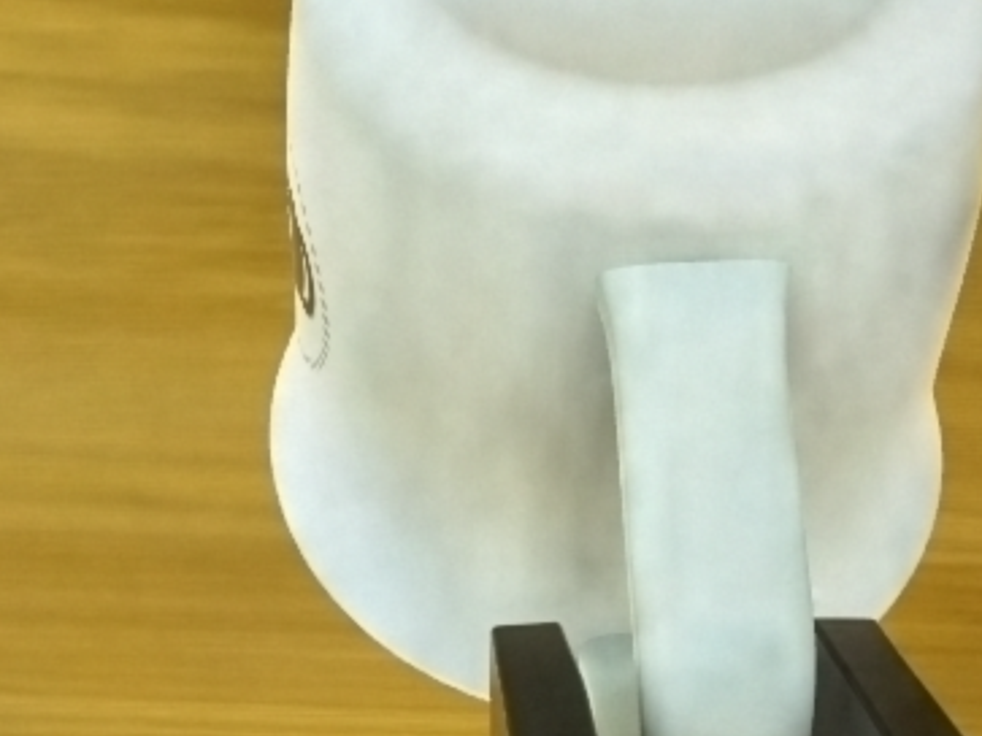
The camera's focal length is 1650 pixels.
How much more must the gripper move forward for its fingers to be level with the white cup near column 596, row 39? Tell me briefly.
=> 0.5 cm from the fingertips.
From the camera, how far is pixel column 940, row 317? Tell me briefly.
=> That's 18.3 cm.
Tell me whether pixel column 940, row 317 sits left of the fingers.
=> nope
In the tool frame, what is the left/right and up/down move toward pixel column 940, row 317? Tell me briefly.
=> Go 3.2 cm right and 3.6 cm up.
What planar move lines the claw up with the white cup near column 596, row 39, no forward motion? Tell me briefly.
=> About 0.9 cm left and 6.8 cm up.
